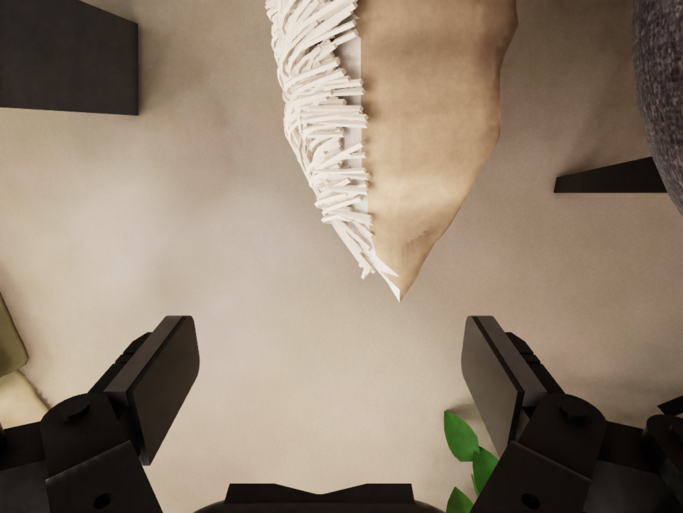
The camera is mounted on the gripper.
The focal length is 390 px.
Would you say the plant near (464, 451) sits under 70 inches away from the camera?
yes
camera to the white fringed pillow near (420, 93) distance pls
Give it in inches.
About 8.5 inches from the camera.
What's the depth of pixel (177, 167) in this frame (inches)?
Roughly 27.3 inches from the viewpoint.
